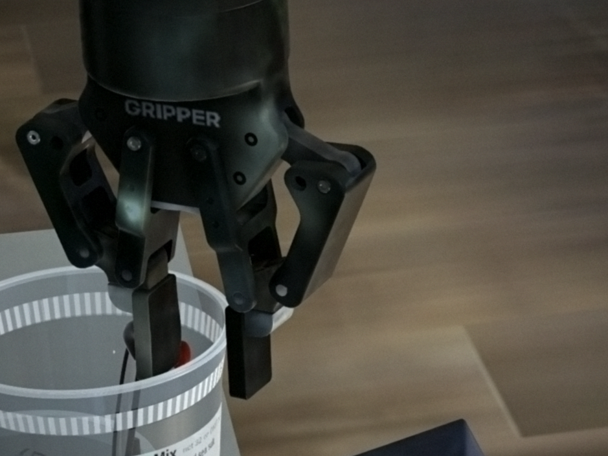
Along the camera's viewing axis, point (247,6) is 115.0 centimetres out.
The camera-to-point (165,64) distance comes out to 115.0 centimetres.
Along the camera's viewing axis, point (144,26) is 114.6 centimetres out.
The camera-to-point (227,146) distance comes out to 118.1 centimetres.
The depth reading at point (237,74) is 115.6 centimetres.
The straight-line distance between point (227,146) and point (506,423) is 165.4 centimetres.
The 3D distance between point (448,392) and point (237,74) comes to 173.1 centimetres.
